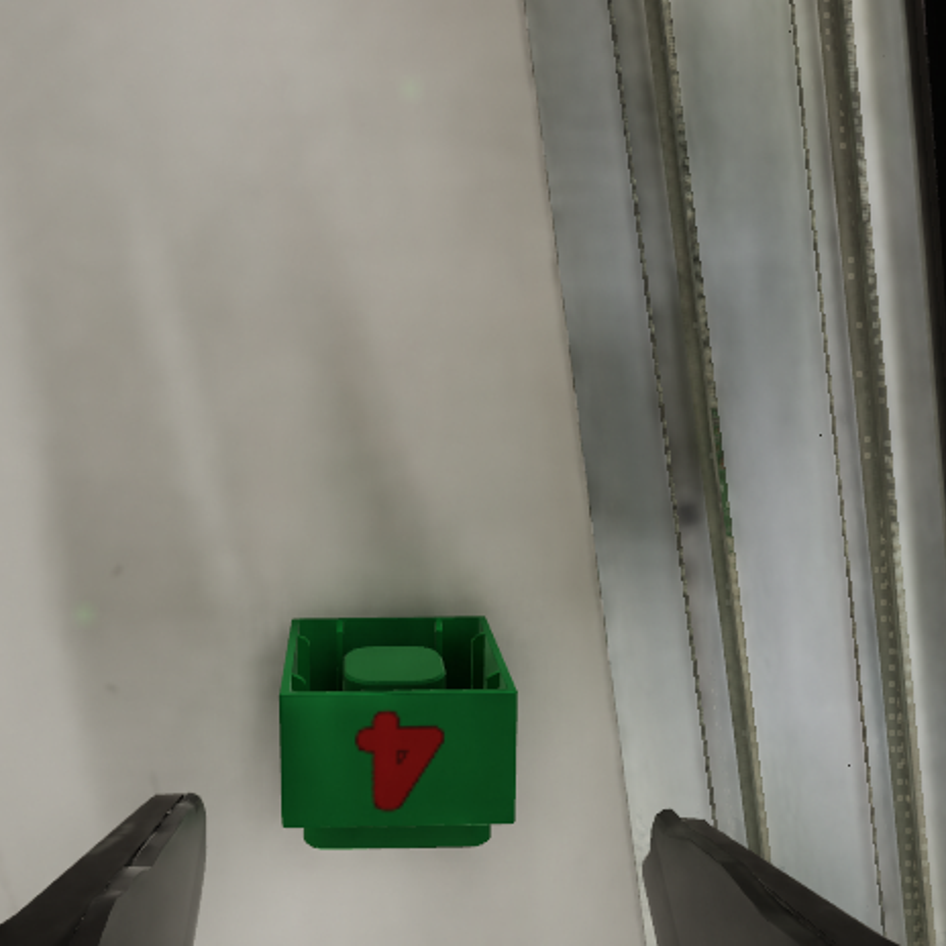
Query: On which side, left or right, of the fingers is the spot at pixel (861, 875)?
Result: right
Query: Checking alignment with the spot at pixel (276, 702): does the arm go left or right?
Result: left
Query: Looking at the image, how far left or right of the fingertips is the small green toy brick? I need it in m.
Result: 0.003 right
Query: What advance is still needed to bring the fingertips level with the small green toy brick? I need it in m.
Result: 0.013
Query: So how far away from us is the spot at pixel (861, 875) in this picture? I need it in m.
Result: 0.193
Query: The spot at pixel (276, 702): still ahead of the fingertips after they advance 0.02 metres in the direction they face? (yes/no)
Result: yes
